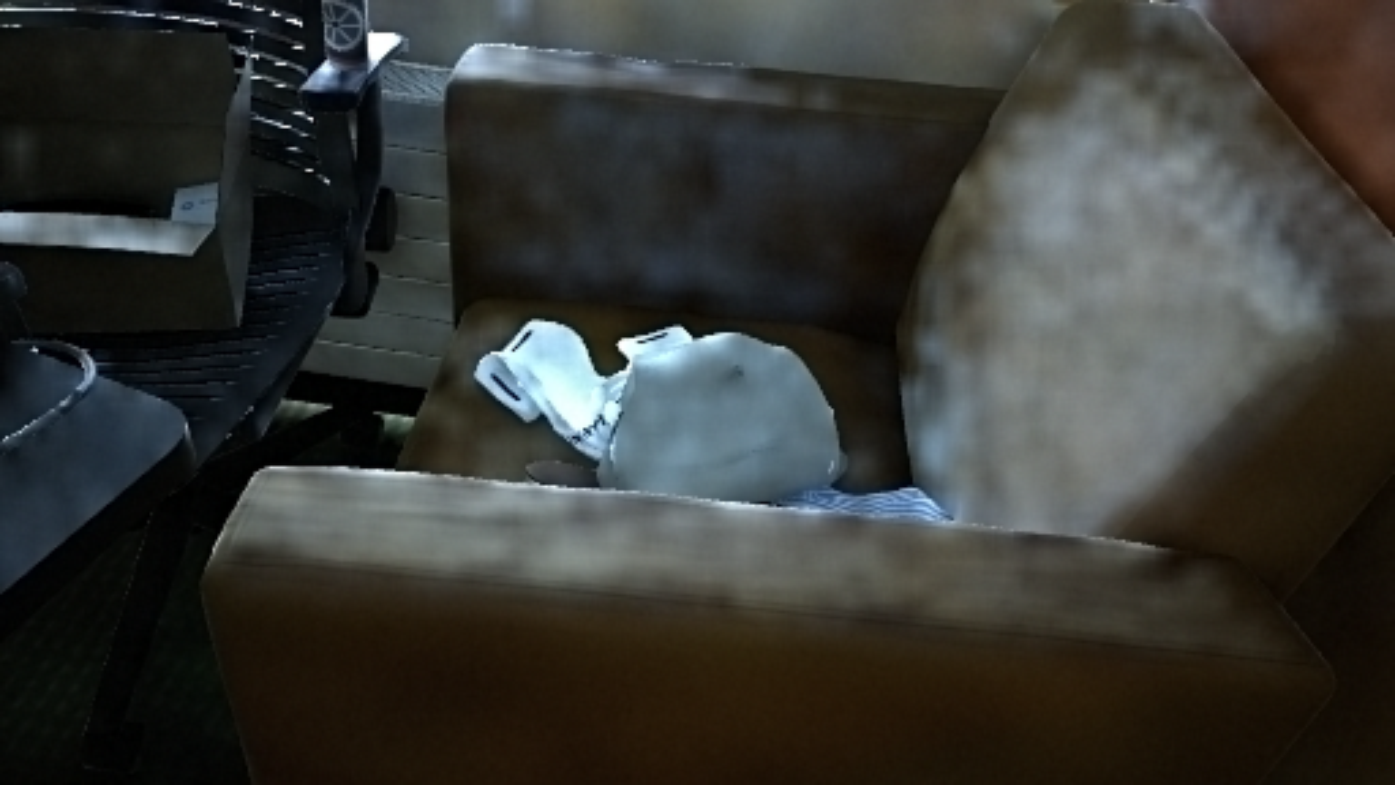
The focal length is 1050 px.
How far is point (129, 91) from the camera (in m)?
1.13
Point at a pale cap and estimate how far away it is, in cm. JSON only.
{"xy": [679, 423], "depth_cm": 89.7}
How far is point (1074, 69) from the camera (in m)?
0.96
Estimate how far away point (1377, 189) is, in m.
0.74
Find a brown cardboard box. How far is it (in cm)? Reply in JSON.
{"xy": [194, 124], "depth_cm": 117.2}
